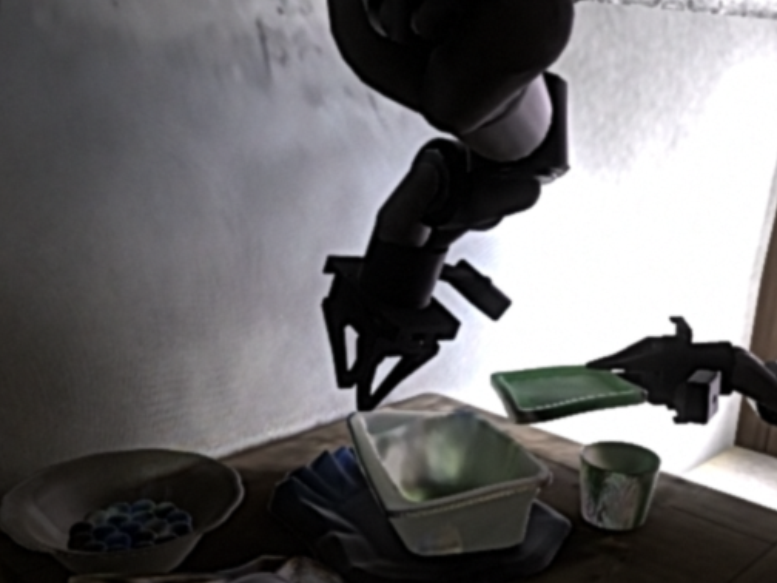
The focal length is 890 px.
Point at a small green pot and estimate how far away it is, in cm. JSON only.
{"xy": [612, 486], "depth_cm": 84.8}
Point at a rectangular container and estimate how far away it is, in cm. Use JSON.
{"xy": [483, 498], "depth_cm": 77.0}
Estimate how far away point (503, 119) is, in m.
0.422
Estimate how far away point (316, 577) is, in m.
0.660
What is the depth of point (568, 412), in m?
0.828
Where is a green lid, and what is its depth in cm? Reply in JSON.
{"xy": [574, 381], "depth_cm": 91.5}
